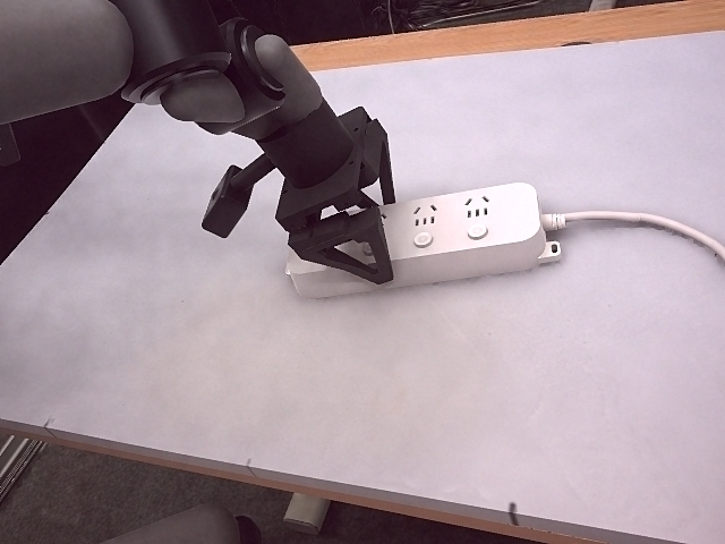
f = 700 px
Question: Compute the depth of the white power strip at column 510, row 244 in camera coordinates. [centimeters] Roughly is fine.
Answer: 51 cm

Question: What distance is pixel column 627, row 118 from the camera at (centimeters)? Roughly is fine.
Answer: 62 cm

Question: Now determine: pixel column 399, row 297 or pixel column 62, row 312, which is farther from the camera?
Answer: pixel column 62, row 312

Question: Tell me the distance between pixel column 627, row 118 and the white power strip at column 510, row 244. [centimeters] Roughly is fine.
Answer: 20 cm

